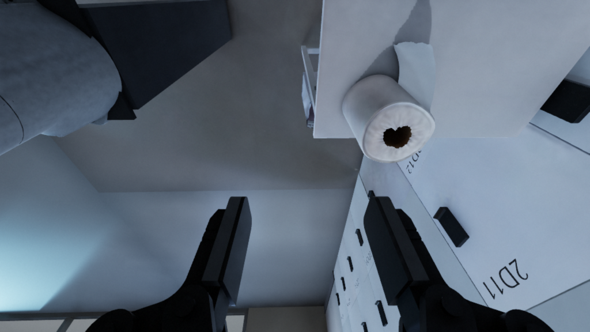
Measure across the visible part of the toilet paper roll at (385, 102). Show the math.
Physical span ≈ 12.8 cm
Edges: (342, 102), (431, 102)
Span in the image = 431 - 342 = 89 px
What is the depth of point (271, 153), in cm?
135.5
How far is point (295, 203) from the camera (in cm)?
166.9
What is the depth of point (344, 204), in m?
1.69
